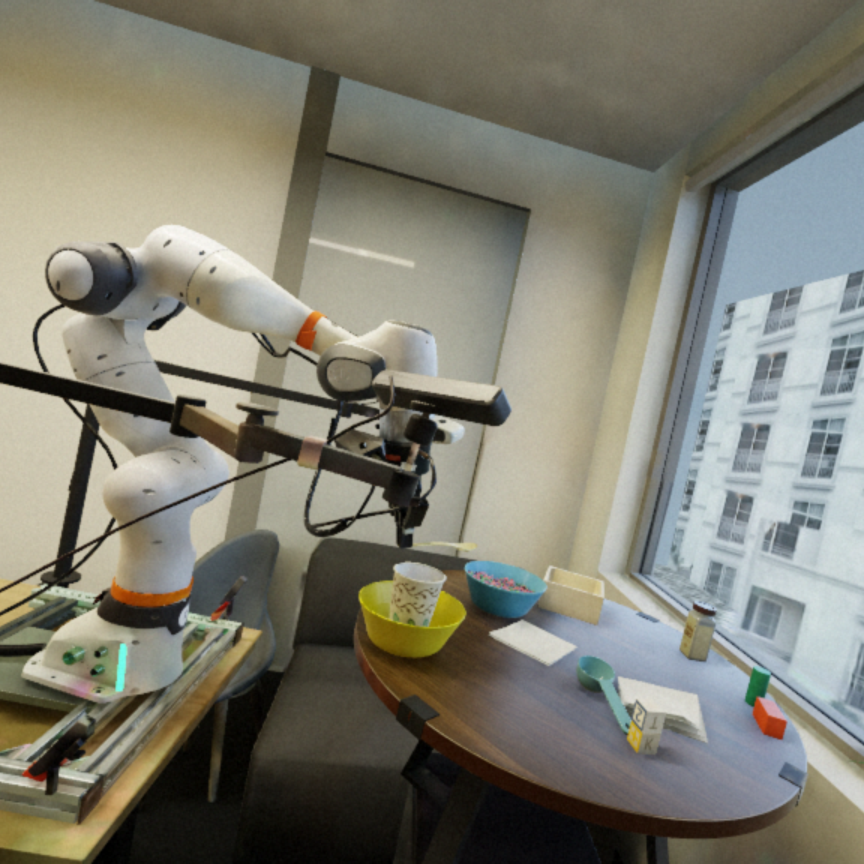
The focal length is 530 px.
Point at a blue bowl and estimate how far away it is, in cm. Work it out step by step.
Location: (494, 599)
Endpoints: (466, 581), (538, 599)
Size in pixels = sqrt((538 - 466)^2 + (599 - 581)^2) = 74 px
True size ≈ 14.7 cm
Distance = focal length * true size / size in pixels = 530 * 14.7 / 74 = 105.3 cm
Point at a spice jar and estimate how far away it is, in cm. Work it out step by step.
Location: (701, 641)
Endpoints: (691, 659), (703, 613)
Size in pixels = sqrt((703 - 691)^2 + (659 - 613)^2) = 48 px
True size ≈ 9.6 cm
Distance = focal length * true size / size in pixels = 530 * 9.6 / 48 = 106.0 cm
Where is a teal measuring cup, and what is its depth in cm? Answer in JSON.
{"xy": [588, 666], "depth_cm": 87.0}
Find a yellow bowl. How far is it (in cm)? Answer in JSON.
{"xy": [425, 638], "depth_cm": 78.3}
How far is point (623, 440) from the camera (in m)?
2.377
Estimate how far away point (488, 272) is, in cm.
251.7
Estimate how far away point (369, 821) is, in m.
1.491
